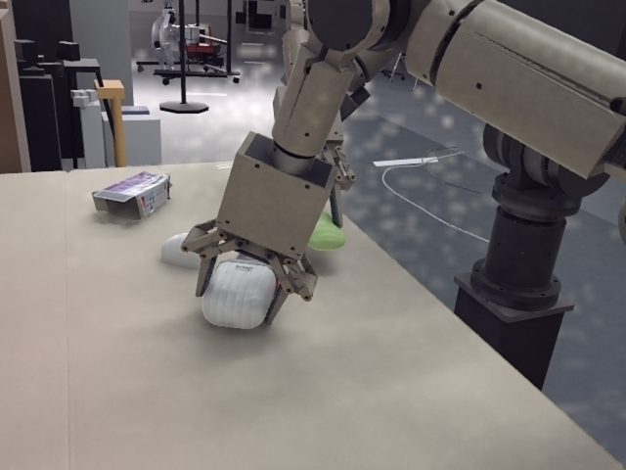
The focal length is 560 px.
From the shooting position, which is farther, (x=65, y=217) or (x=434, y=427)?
(x=65, y=217)

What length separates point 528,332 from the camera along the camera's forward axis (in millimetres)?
865

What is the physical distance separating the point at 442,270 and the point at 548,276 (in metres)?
1.69

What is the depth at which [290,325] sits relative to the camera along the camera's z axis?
0.58 metres

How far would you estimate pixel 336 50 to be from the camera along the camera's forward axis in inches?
15.20

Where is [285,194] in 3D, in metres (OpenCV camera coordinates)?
(-0.023, -0.033, 0.458)

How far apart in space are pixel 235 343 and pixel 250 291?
0.05 meters

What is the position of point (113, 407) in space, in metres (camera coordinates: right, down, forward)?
(-0.160, 0.139, 0.454)

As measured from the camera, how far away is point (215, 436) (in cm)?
43.4

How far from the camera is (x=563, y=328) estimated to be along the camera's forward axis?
2145 millimetres

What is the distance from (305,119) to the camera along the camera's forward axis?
1.355ft

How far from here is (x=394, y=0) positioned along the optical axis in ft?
1.24

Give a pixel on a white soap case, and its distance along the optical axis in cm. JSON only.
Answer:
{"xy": [230, 283], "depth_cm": 56.7}

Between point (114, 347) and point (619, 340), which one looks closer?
point (114, 347)

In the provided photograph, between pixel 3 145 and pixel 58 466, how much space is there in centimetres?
155.7

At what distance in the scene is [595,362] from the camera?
1953mm

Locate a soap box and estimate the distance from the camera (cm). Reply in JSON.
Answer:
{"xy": [146, 188], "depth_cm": 81.1}

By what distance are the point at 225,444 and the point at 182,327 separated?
0.17 meters
